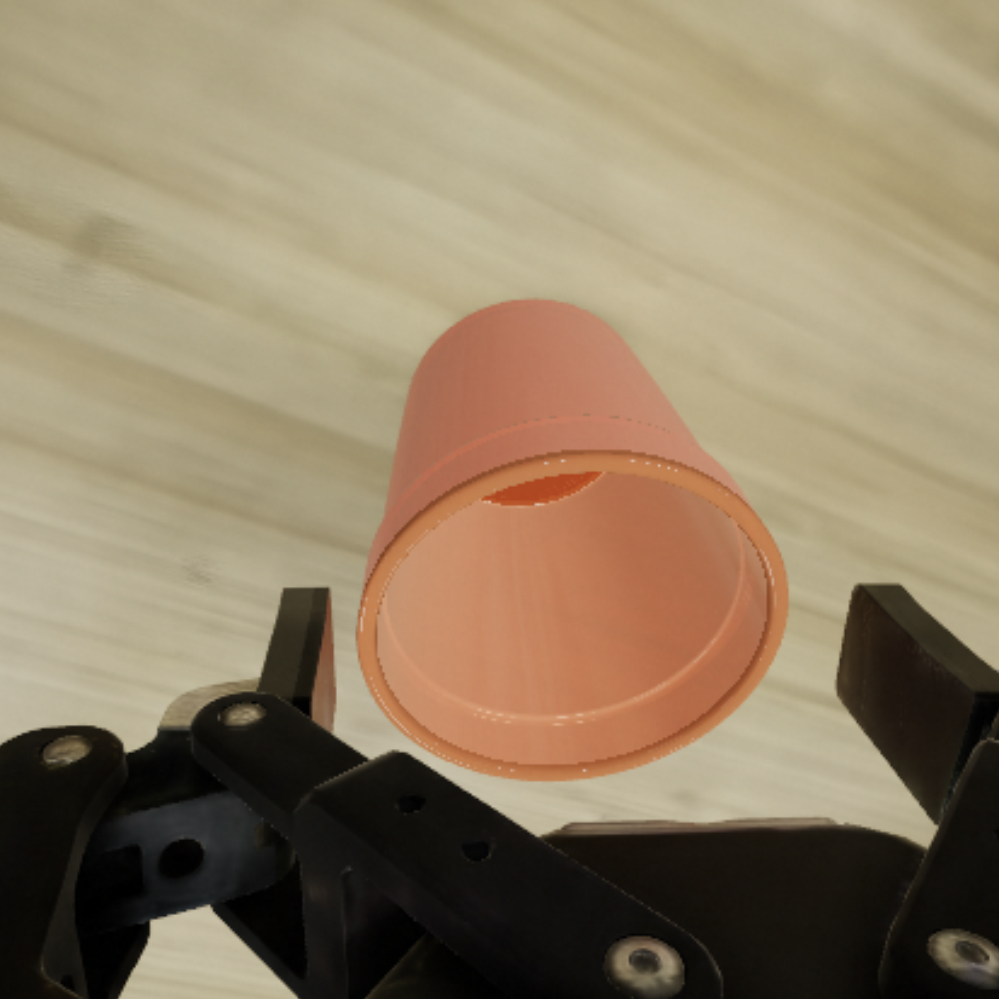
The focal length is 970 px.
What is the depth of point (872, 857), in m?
0.095
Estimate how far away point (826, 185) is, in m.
0.206
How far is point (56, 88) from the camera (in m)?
0.184
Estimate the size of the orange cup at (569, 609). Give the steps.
Real span ~ 8.8 cm
Edge pixels: (406, 402), (679, 749)
Apparent span = sqrt((679 - 406)**2 + (749 - 402)**2) = 442 px
